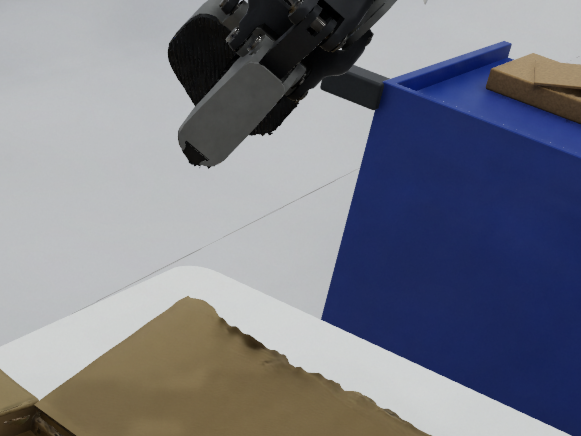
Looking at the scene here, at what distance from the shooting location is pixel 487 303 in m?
1.55

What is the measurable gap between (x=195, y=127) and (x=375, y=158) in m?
1.09

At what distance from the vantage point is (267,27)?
496 mm

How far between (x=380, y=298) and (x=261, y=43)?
1.16 metres

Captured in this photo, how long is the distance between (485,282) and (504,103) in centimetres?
25.7

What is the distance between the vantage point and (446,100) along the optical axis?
5.298ft

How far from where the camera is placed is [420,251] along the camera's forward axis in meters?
1.58

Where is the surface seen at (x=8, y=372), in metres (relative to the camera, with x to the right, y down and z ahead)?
(-0.225, 0.123, 1.030)

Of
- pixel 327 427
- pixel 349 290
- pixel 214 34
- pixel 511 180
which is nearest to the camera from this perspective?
pixel 214 34

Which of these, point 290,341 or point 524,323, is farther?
point 524,323

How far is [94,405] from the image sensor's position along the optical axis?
691 millimetres

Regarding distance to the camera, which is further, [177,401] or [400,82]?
[400,82]

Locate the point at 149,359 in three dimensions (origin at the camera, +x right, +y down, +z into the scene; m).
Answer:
(-0.078, 0.079, 0.716)

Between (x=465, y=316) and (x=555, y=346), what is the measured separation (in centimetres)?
11.7

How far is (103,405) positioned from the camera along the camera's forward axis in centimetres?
69.1

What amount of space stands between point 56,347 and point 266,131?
562 millimetres

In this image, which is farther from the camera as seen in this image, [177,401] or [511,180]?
[511,180]

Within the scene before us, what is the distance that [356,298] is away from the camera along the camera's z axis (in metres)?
1.65

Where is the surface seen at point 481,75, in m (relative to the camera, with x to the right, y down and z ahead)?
(0.262, -0.196, 1.763)

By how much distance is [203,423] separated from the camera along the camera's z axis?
26.71 inches

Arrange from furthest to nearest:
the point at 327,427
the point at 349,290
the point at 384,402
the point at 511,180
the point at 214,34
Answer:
the point at 349,290 > the point at 511,180 > the point at 384,402 > the point at 327,427 > the point at 214,34

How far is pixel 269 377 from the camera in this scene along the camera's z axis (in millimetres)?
703

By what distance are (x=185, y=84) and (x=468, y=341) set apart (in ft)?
3.49
